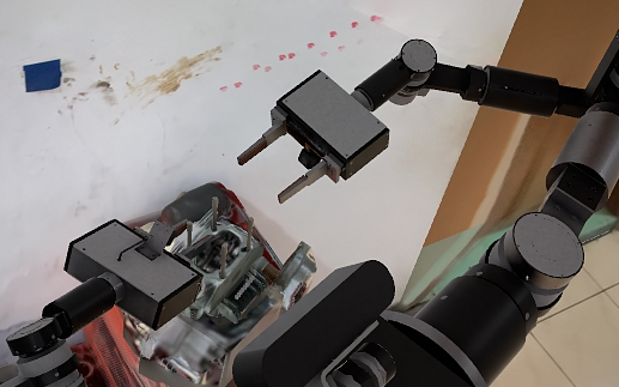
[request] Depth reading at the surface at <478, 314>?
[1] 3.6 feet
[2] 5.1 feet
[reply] 1
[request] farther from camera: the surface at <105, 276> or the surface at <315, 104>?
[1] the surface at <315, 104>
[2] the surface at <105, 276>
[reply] 1
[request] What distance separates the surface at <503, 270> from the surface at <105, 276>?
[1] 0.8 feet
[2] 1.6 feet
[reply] 2
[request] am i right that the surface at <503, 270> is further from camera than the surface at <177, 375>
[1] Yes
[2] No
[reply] 2
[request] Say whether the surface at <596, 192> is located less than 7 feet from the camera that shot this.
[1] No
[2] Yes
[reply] 2
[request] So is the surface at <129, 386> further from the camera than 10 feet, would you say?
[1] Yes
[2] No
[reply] 2
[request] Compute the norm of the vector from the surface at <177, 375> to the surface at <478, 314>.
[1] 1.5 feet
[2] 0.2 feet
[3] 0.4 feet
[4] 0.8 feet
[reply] 1
